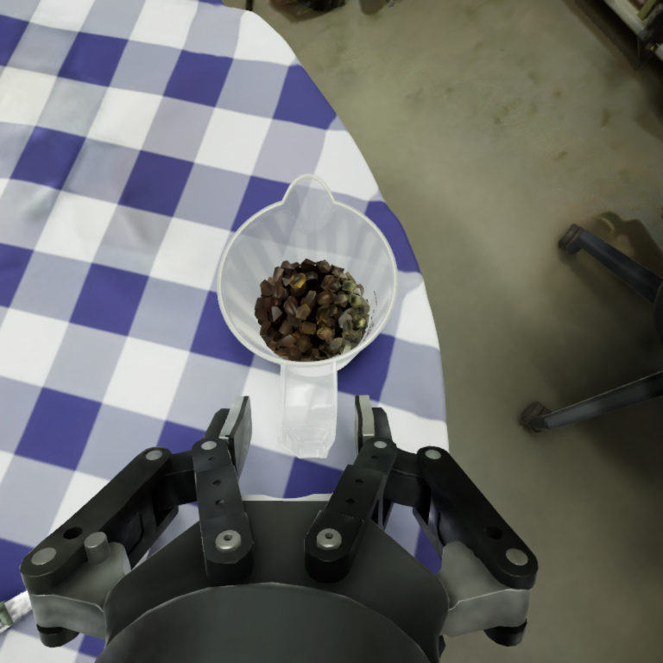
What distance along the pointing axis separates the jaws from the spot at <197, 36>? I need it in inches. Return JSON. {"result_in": 8.5}
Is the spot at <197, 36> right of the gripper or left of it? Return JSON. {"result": "left"}
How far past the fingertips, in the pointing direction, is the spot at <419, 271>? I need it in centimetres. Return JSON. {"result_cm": 10.7}
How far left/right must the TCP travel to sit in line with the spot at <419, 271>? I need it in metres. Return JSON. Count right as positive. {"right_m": 0.071}
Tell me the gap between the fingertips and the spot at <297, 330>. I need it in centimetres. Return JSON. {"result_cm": 6.0}
